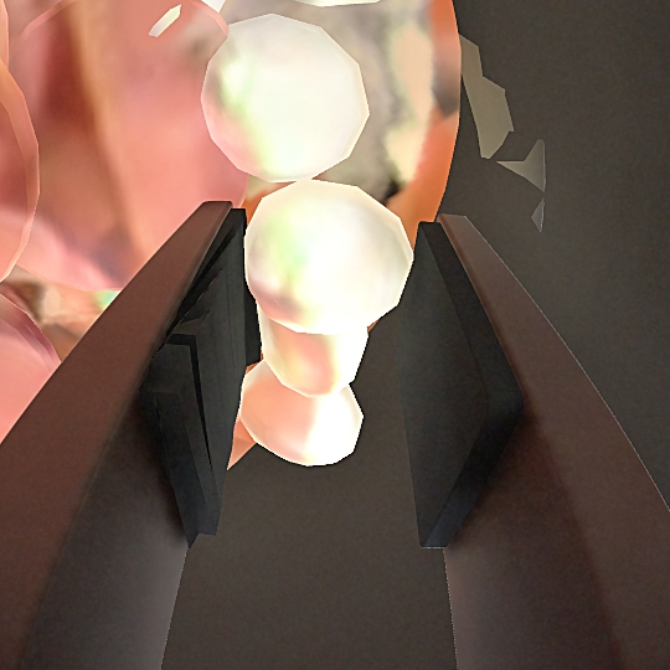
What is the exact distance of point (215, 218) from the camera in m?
0.053

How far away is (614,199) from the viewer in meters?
0.053

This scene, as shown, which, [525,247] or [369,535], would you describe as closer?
[525,247]

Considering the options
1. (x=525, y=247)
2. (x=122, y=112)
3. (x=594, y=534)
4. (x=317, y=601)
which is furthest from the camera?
(x=317, y=601)

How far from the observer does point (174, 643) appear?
9.7 cm

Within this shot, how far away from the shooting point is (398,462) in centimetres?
10.7

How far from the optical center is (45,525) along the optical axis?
2.0cm

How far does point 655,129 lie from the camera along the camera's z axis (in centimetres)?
4.0

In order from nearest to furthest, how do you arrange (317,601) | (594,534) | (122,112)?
(594,534) < (122,112) < (317,601)

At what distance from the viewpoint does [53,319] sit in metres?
0.071

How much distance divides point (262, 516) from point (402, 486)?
4.4cm

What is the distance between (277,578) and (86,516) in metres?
0.101

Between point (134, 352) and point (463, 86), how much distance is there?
0.070 m

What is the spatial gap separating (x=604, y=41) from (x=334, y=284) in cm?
4.6

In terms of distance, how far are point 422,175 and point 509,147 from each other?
20 millimetres

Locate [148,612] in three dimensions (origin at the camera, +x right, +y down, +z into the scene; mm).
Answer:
(-16, 25, 32)

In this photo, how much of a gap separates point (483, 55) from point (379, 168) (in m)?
0.027

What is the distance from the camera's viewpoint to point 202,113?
0.162ft

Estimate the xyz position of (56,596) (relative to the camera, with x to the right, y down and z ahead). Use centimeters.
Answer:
(-1.5, 1.5, 1.8)

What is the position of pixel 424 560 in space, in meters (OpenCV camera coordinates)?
(0.021, 0.051, 0.091)

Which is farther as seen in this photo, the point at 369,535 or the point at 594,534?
the point at 369,535

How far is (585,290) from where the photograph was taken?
0.215 feet

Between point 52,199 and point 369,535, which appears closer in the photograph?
point 52,199
